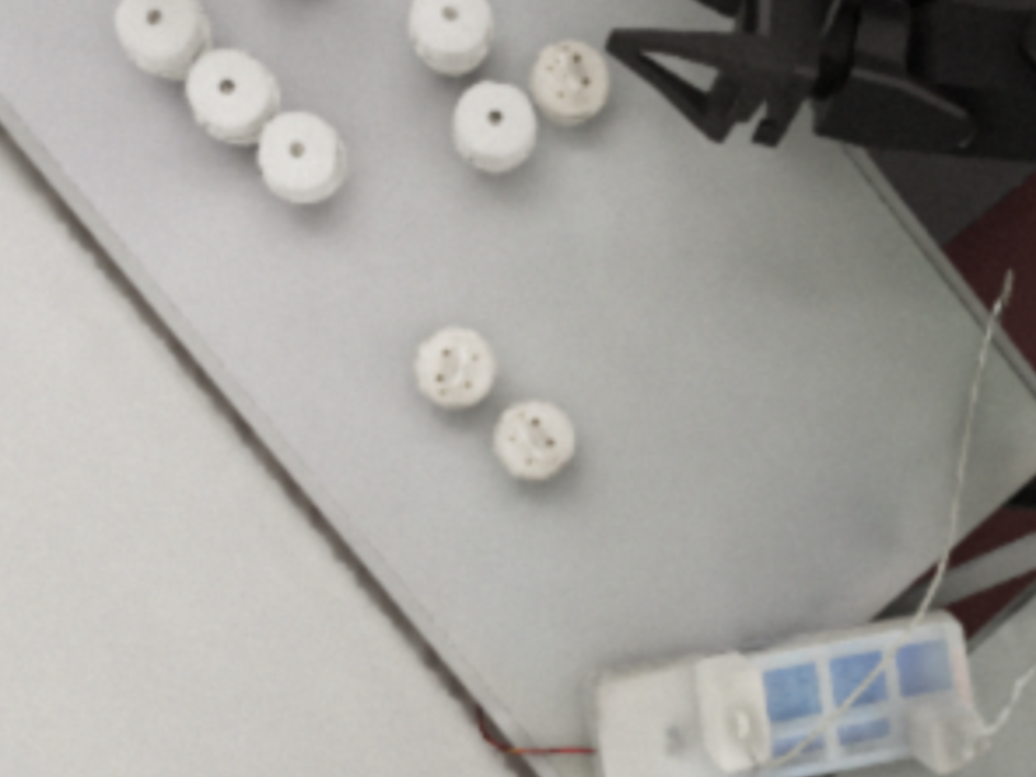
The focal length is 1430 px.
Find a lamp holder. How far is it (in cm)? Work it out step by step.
Pixel: (274, 162)
Endpoints: (302, 112), (302, 203)
Size in pixels = 203 − 112 = 91 px
Actual size ≈ 5.1 cm
Distance from the camera = focal length × actual size ÷ size in pixels = 1430 × 5.1 ÷ 91 = 80.1 cm
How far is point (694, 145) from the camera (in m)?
0.91
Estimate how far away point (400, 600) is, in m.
0.88
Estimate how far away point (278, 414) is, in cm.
87.3
